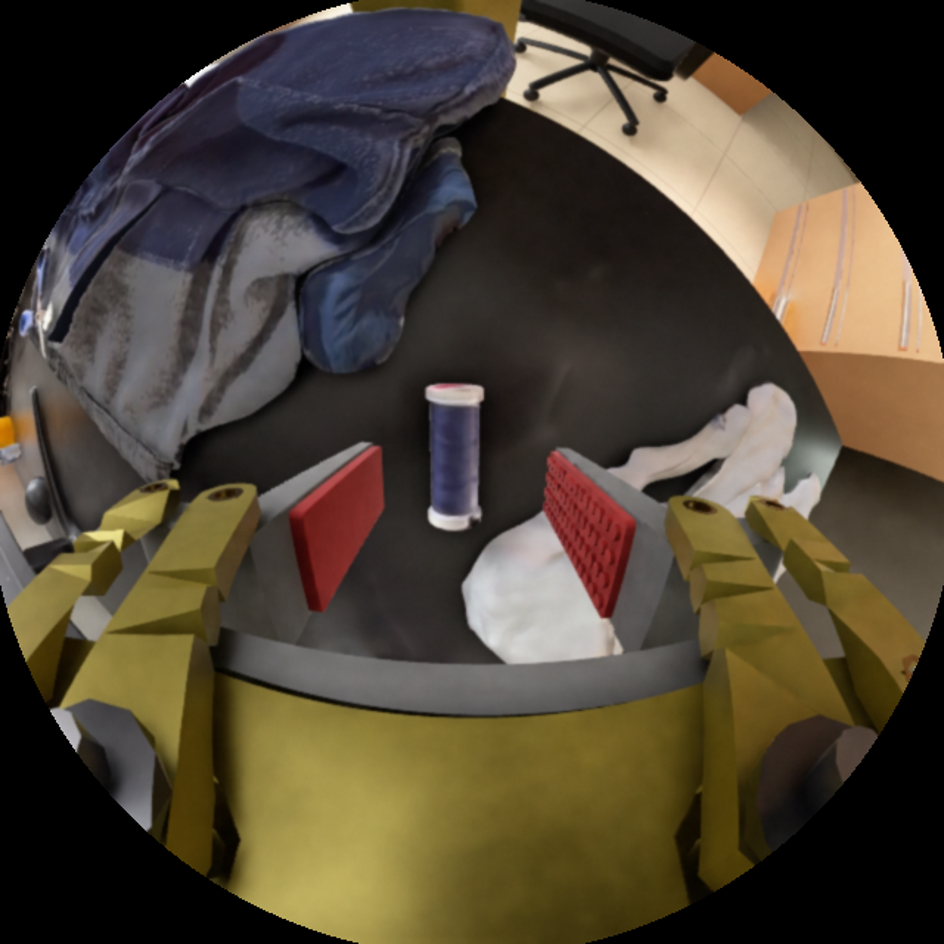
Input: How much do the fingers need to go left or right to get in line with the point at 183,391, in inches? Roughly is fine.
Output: left 6 inches
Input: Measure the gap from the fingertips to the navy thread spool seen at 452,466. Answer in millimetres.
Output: 22 millimetres
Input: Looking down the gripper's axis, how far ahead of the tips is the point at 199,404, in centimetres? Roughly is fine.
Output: 3 centimetres
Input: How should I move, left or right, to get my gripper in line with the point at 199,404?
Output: left
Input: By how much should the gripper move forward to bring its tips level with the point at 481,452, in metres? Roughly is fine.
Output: 0.04 metres
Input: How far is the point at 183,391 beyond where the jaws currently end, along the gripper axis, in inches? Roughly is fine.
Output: 1 inch
